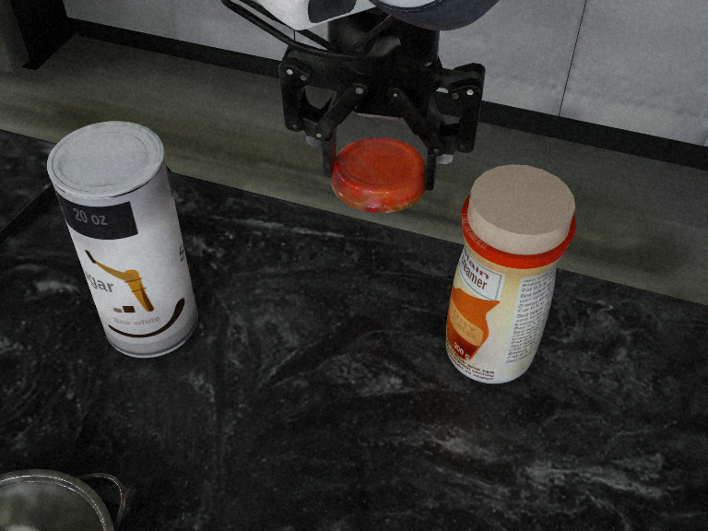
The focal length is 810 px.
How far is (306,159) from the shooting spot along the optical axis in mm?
2320

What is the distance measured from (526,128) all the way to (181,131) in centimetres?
102.3

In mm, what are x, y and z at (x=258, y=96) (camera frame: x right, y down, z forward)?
(-296, -525, 2518)

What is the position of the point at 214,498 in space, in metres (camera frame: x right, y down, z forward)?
(-0.099, 0.165, 0.574)

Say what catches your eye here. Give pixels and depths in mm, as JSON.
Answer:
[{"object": "small silver pot", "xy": [118, 519], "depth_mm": 515}, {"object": "white canister", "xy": [146, 298], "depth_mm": 603}, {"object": "creamer jar", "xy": [489, 331], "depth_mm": 587}]

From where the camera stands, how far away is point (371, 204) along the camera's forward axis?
0.609 meters

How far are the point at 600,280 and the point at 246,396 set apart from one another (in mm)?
326

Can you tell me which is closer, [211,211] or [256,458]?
[256,458]

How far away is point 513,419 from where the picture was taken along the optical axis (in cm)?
62.0

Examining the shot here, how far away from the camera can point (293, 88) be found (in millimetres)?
572

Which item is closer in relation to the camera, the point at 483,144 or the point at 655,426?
the point at 655,426

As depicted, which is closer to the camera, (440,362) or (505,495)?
(505,495)

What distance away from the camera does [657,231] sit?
2136mm

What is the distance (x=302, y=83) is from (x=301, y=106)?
0.122ft

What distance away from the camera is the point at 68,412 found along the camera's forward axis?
620 millimetres

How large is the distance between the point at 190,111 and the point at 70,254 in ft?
5.935

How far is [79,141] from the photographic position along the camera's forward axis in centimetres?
56.0

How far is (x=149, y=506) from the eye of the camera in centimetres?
56.9
